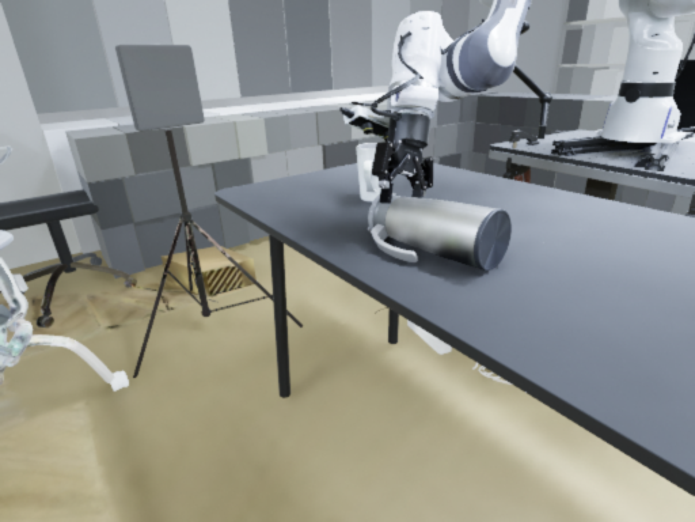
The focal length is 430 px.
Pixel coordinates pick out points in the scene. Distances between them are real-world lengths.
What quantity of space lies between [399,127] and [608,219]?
0.477 m

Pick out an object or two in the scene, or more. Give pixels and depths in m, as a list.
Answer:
- tall lidded container (443, 238): 0.676 m

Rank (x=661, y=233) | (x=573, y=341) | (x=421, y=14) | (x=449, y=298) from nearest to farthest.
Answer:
(x=573, y=341) → (x=449, y=298) → (x=421, y=14) → (x=661, y=233)

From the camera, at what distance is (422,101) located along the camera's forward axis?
0.714 meters

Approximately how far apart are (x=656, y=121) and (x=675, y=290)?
2.161 feet

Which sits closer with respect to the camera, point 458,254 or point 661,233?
point 458,254

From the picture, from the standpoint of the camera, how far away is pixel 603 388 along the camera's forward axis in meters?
0.435

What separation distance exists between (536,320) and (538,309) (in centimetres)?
2.9

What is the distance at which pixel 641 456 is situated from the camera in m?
0.372

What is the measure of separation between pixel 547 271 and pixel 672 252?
0.781ft

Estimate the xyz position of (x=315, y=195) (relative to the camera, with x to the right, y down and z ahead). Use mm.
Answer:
(-82, -170, 1110)

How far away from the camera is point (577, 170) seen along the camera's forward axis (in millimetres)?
1113

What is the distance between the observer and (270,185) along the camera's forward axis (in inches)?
47.79

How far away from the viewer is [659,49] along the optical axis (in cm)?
100.1

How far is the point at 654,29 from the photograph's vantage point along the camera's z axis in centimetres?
102.7

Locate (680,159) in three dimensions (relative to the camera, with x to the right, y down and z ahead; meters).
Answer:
(0.839, -0.254, 1.081)

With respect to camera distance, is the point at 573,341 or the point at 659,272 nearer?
the point at 573,341

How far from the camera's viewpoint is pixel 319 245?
803mm
